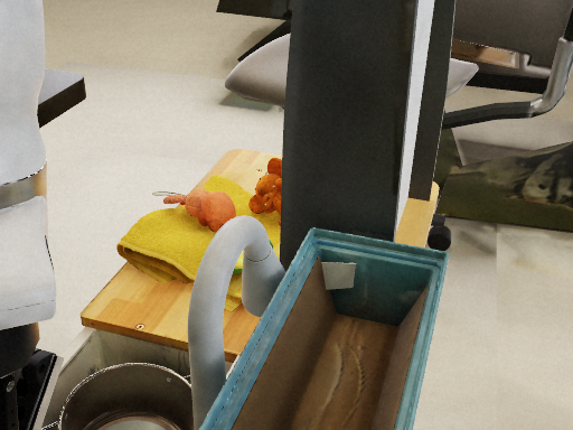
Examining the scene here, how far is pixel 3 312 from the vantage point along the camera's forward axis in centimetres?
26.7

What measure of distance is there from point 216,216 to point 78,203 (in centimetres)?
134.4

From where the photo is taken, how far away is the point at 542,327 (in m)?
1.545

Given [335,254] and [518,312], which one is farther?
[518,312]

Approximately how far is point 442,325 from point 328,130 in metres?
1.159

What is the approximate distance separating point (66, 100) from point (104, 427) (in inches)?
14.03

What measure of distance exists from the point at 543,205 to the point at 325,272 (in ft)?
5.292

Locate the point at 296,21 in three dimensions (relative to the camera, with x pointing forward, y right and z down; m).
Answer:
(0.444, 0.006, -0.126)

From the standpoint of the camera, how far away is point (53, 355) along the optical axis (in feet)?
1.376

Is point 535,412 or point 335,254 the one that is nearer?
point 335,254

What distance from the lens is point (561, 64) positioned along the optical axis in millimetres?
1732

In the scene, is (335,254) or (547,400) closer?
(335,254)

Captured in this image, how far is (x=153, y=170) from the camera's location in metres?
2.148

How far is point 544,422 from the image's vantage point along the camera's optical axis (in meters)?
1.306

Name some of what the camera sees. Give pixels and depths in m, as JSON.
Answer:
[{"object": "orange-red plush toy", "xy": [208, 206], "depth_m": 0.730}, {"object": "tap spout", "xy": [208, 329], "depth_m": 0.366}]

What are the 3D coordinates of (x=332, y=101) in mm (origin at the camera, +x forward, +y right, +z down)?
(463, 32, -78)

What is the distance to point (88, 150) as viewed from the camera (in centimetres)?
225.8

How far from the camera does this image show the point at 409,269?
47.0 centimetres
